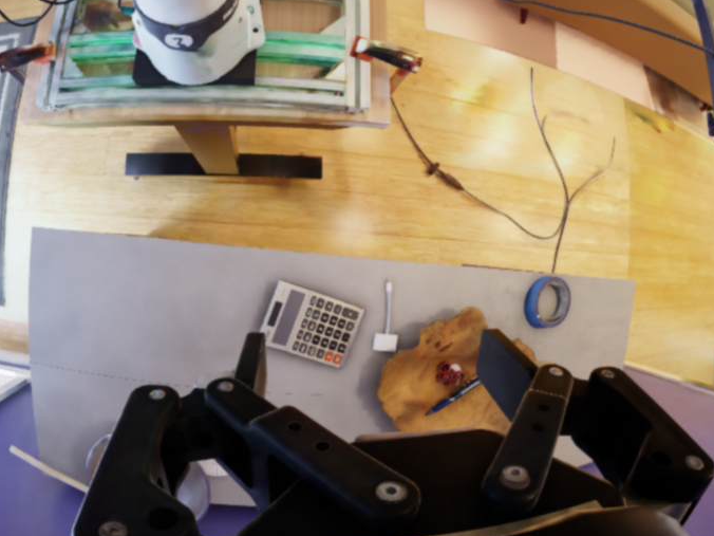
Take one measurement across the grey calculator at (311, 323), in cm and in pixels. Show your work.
Actual span ≈ 10.0 cm
Endpoints: (300, 356), (322, 293)
Span in the image = √((322 − 300)² + (356 − 293)²) = 67 px
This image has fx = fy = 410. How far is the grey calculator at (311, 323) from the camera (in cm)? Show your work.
Depth = focal length × actual span ÷ span in the image = 410 × 10.0 ÷ 67 = 61.2 cm
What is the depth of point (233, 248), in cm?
59.4
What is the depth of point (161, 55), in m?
0.447
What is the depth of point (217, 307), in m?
0.590
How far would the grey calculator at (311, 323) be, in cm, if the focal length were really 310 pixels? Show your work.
Depth = focal length × actual span ÷ span in the image = 310 × 10.0 ÷ 67 = 46.3 cm
